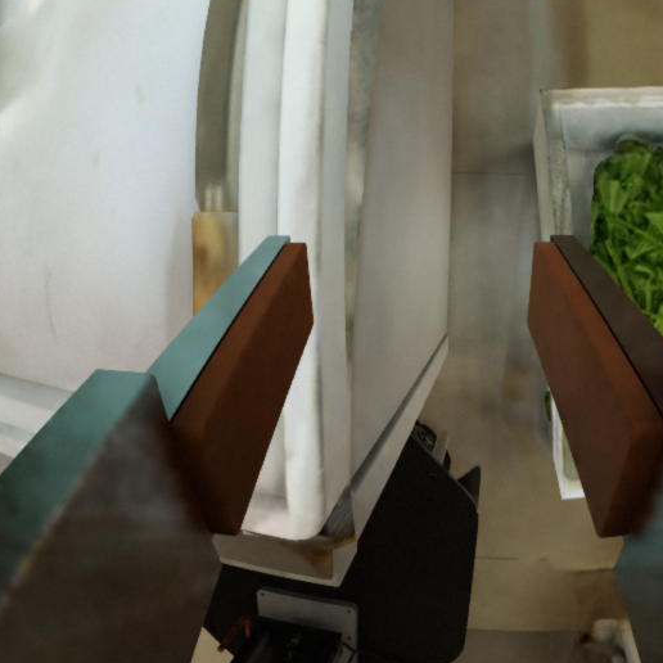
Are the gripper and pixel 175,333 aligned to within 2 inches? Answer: No.
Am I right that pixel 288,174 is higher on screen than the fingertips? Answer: Yes.
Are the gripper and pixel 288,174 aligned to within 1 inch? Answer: No.
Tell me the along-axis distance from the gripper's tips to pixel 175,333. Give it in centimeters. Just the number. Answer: 9.7
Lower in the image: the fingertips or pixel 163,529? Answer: Pixel 163,529.
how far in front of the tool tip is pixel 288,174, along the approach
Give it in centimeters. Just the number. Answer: 7.9
